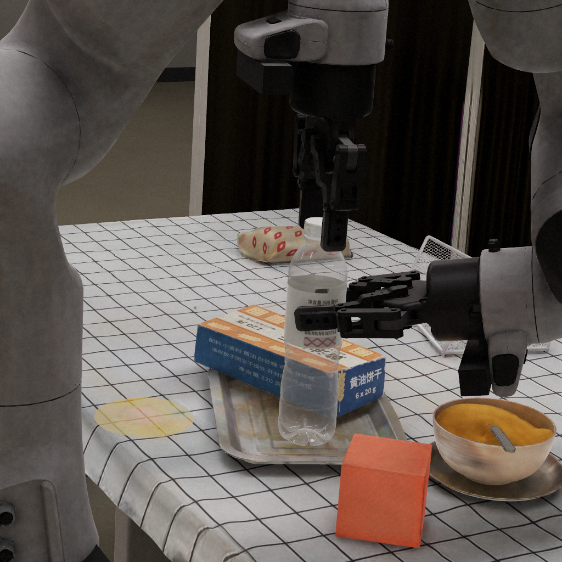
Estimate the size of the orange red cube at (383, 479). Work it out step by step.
Real size: about 9.2 cm
Endpoints: (375, 542), (390, 438)
Size in the image = sqrt((390 - 375)^2 + (542 - 438)^2) = 105 px
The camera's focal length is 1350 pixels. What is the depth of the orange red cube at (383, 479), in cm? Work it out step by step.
Depth = focal length * real size / size in the image = 1350 * 9.2 / 105 = 118.3 cm
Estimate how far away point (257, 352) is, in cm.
140.6
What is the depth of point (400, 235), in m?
2.450
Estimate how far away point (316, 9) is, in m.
1.153
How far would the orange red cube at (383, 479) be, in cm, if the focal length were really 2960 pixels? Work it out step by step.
Depth = focal length * real size / size in the image = 2960 * 9.2 / 105 = 259.4 cm
